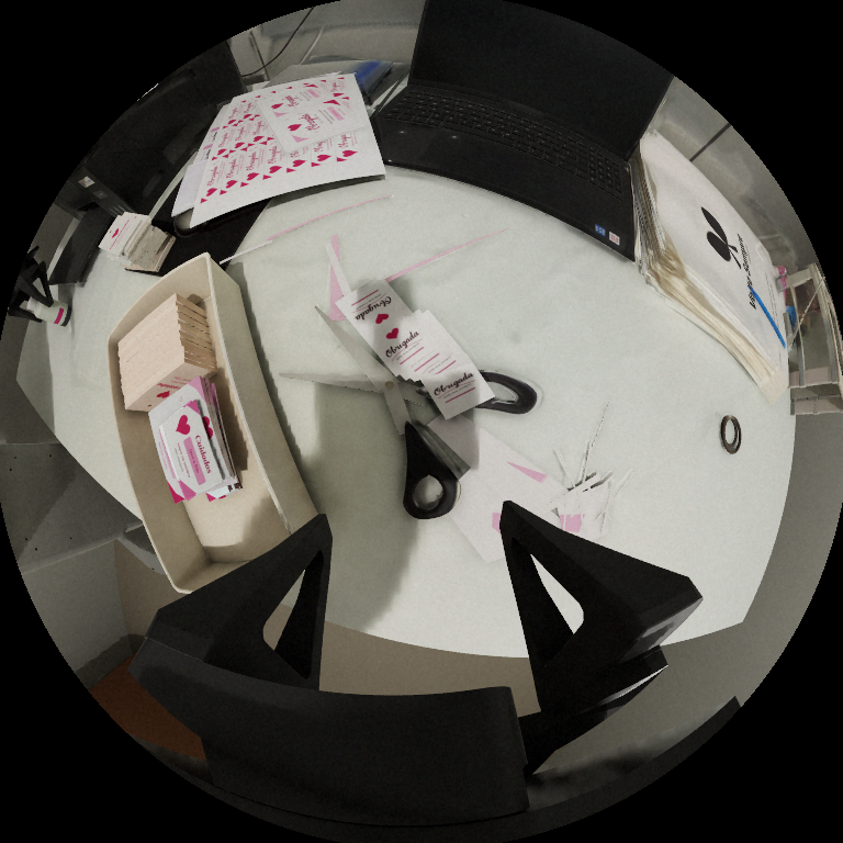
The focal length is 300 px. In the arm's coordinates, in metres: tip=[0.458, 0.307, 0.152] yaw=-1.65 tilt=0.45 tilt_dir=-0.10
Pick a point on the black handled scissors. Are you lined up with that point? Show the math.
Black handled scissors: at (396, 389)
Where the gripper would land: (411, 477)
Offset right in the image ≈ -0.007 m
Offset up in the image ≈ 0.069 m
Image right, in the arm's axes = (cos(yaw), sin(yaw)) = (cos(-1.65), sin(-1.65)) = (-0.079, -0.997)
Image up, in the arm's axes = (-sin(yaw), cos(yaw)) = (0.997, -0.079)
Move = offset right × image right + offset up × image up = -0.007 × (-0.079, -0.997) + 0.069 × (0.997, -0.079) = (0.069, 0.002) m
Goal = tip + move = (0.458, 0.307) + (0.069, 0.002) = (0.527, 0.309) m
Distance to move = √(0.069² + 0.002²) = 0.069 m
Lined up (within 0.02 m)? 0.069 ≥ 0.02, so no
